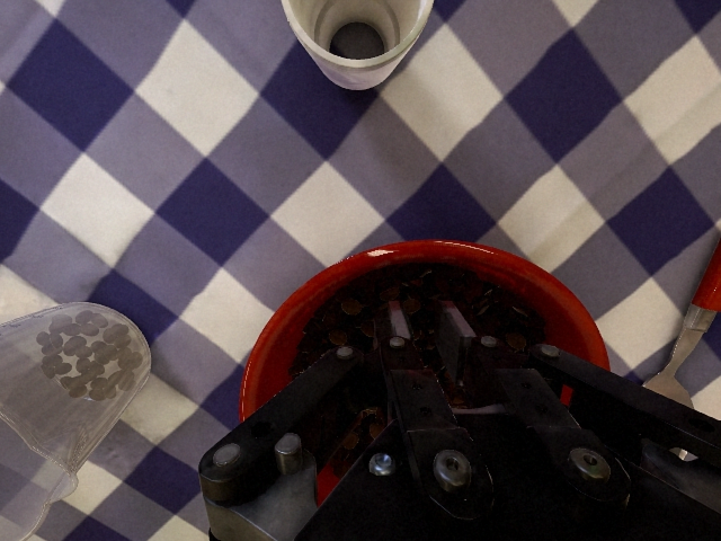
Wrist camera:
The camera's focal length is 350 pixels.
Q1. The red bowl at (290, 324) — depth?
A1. roughly 14.5 cm

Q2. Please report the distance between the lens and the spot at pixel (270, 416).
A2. roughly 8.7 cm

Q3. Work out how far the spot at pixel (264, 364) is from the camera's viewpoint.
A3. roughly 14.8 cm

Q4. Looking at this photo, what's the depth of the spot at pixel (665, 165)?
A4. roughly 18.1 cm

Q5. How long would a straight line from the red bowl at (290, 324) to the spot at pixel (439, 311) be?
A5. roughly 6.5 cm

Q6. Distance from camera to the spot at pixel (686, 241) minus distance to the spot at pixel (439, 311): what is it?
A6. roughly 3.5 cm

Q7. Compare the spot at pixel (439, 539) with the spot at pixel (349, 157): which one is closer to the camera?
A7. the spot at pixel (439, 539)

